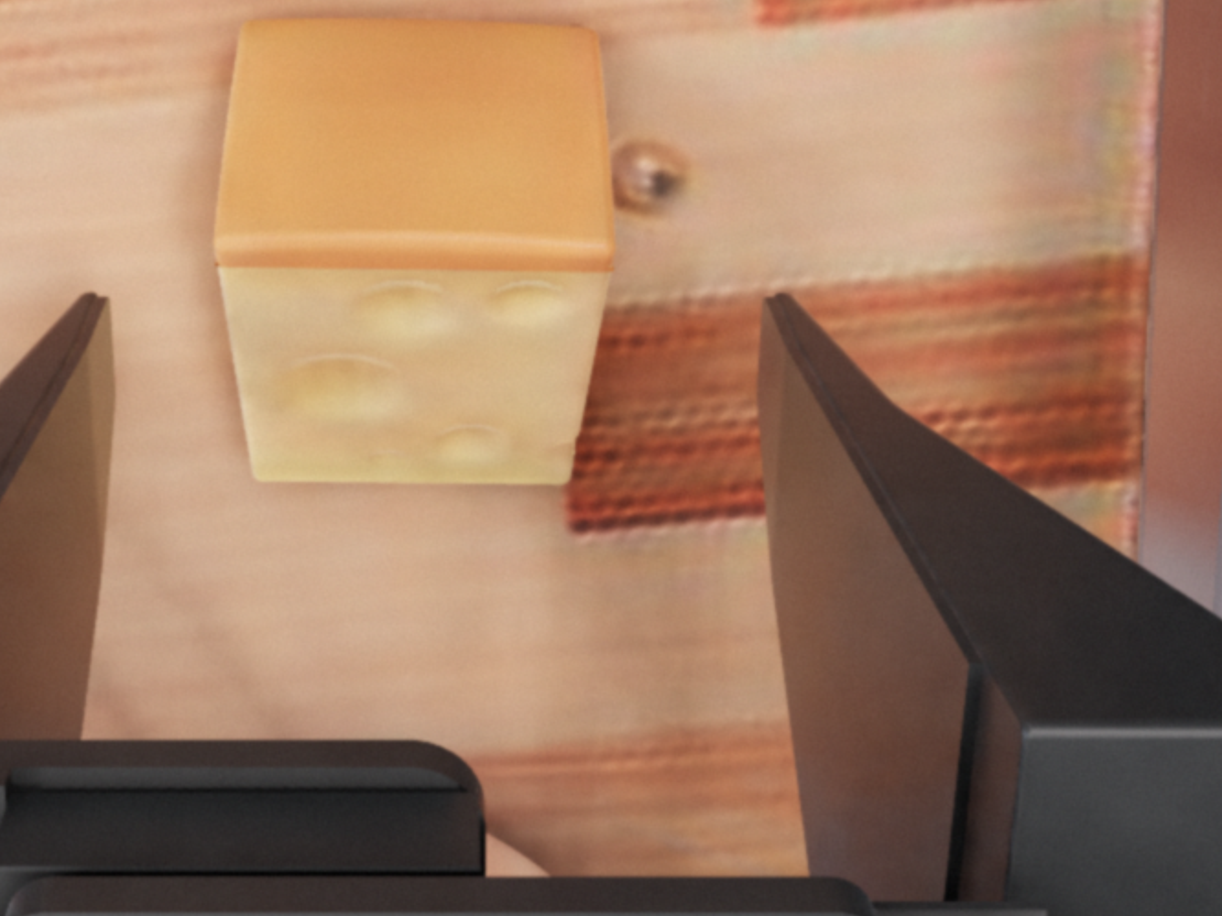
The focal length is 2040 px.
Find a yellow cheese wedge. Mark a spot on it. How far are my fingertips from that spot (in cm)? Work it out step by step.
Where the fingertips would meet: pixel (436, 349), depth ≈ 20.6 cm
Yellow cheese wedge: pixel (480, 191), depth ≈ 19.4 cm
Forward = object depth − fingertip depth = 19.4 − 20.6 = -1.2 cm
Right of the fingertips ≈ 0.4 cm
Down from the fingertips ≈ -1.6 cm
Distance = √(forward² + right² + down²) = √((-1.2)² + 0.4² + (-1.6)²) = 2.0 cm
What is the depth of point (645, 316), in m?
0.232
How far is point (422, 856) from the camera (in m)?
0.120
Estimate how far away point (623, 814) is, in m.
0.265
